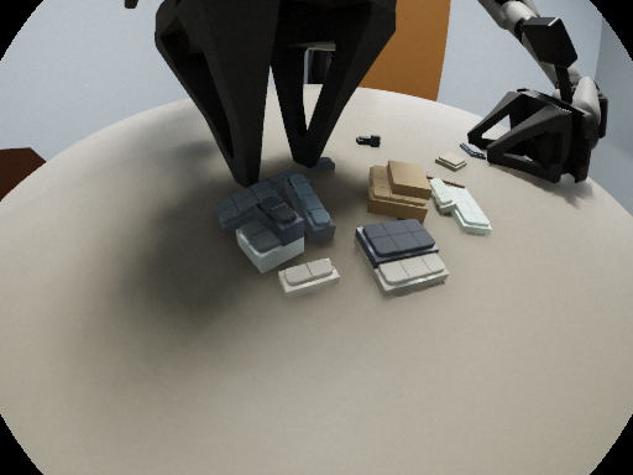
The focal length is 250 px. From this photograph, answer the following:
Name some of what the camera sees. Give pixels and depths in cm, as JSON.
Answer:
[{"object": "rectangular block", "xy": [262, 252], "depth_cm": 6.9}, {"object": "dark grey block", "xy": [409, 231], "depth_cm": 7.7}, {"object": "pale flat tile", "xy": [464, 214], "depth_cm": 9.3}, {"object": "tan stepped block", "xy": [399, 173], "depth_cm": 9.9}, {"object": "narrow pale block", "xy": [439, 189], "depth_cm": 10.5}]

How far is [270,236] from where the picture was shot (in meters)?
0.072

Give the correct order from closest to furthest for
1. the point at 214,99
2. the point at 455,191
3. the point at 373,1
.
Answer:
the point at 373,1 < the point at 214,99 < the point at 455,191

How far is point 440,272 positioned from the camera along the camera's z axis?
0.070 m

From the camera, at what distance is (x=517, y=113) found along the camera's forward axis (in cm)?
16.2

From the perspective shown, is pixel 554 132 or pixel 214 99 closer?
pixel 214 99

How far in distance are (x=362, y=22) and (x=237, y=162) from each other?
0.070m

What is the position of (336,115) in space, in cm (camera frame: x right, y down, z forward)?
(0.9, -5.1, 9.5)

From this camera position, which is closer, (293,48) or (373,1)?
(373,1)

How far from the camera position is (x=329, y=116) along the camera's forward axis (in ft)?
0.306

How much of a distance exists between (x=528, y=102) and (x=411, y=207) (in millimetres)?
204

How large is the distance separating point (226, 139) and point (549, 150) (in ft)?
0.783

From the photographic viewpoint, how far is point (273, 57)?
100mm

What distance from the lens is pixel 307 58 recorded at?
532mm

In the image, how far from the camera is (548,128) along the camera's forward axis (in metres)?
0.120

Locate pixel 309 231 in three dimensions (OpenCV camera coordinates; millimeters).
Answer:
(-2, -2, 82)

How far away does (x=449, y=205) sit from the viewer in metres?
0.098

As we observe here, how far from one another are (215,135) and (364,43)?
0.224 feet
